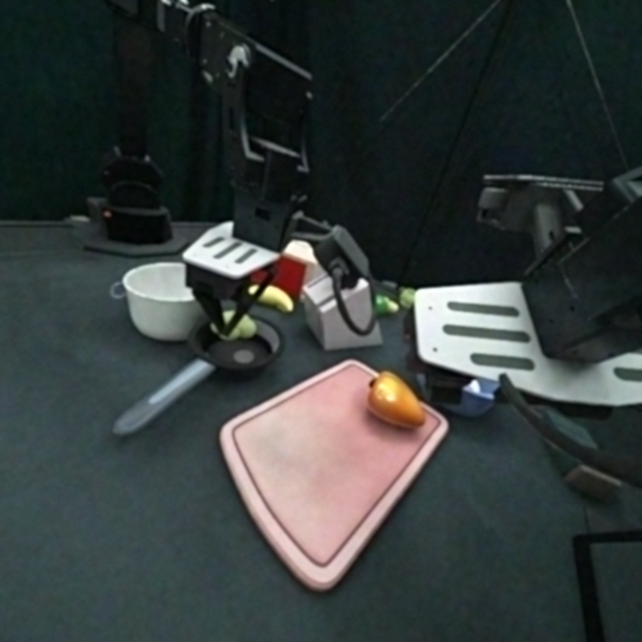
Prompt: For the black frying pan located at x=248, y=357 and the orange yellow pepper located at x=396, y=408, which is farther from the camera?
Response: the black frying pan

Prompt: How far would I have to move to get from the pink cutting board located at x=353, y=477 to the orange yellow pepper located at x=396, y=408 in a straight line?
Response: 7.8 cm

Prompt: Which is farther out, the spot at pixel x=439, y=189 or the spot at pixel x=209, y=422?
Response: the spot at pixel x=439, y=189

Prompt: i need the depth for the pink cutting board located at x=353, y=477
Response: 22.7 cm

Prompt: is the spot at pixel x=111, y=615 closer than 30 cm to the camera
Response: yes

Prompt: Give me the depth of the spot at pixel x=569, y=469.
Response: 28.4 cm

